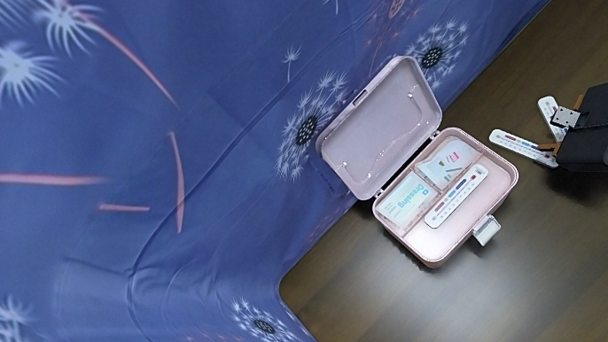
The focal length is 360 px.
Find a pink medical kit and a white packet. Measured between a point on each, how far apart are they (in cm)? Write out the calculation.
Pink medical kit: at (388, 101), depth ≈ 63.2 cm
White packet: at (444, 173), depth ≈ 66.4 cm
Difference in the image plane ≈ 16.2 cm
Depth difference = 66.4 − 63.2 = 3.2 cm
Distance = √(difference in the image plane² + depth difference²) = √(16.2² + 3.2²) = 16.5 cm
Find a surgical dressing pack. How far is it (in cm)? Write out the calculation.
Position in the image: (403, 213)
Opposite edges: (389, 218), (424, 181)
Span in pixels = √((424 − 389)² + (218 − 181)²) = 51 px
Actual span ≈ 9.5 cm
Depth = focal length × actual span ÷ span in pixels = 360 × 9.5 ÷ 51 = 67.1 cm
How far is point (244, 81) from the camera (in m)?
0.39
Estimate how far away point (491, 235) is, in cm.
63.2
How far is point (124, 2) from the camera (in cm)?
25.8
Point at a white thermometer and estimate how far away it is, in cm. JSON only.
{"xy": [531, 148], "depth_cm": 73.7}
